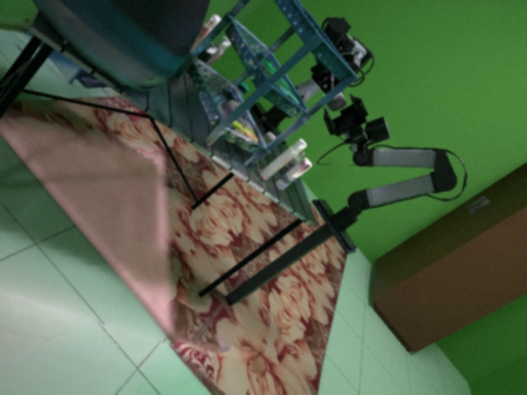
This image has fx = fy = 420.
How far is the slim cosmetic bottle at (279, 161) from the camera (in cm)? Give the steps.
Physical size ≈ 12.5 cm
Edge pixels: (261, 177), (295, 149)
Size in the image = √((295 − 261)² + (177 − 149)²) = 44 px
Distance = focal length × physical size / size in the image = 420 × 12.5 / 44 = 119.3 cm
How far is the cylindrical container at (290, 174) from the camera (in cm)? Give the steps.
Physical size ≈ 12.2 cm
Edge pixels: (276, 186), (309, 160)
Size in the image = √((309 − 276)² + (186 − 160)²) = 42 px
Distance = focal length × physical size / size in the image = 420 × 12.2 / 42 = 122.0 cm
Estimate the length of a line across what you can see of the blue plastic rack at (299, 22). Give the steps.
Physical size ≈ 33.8 cm
Edge pixels: (213, 27), (298, 129)
Size in the image = √((298 − 213)² + (129 − 27)²) = 133 px
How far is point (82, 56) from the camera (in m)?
0.823
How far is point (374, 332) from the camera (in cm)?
255.3
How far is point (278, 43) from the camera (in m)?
1.181
